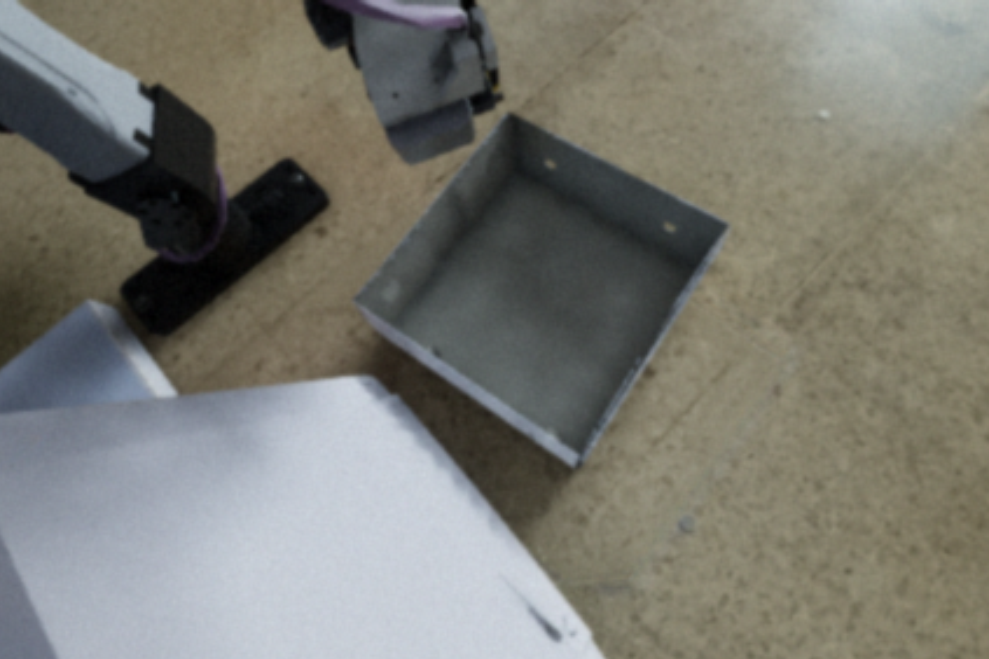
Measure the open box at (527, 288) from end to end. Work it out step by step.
Real span ≈ 21.1 cm
Edge pixels: (463, 390), (608, 163)
Apparent span = √((608 − 463)² + (390 − 163)²) = 269 px
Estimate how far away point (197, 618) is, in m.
0.181
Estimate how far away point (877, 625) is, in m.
0.351
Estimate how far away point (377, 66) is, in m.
0.237
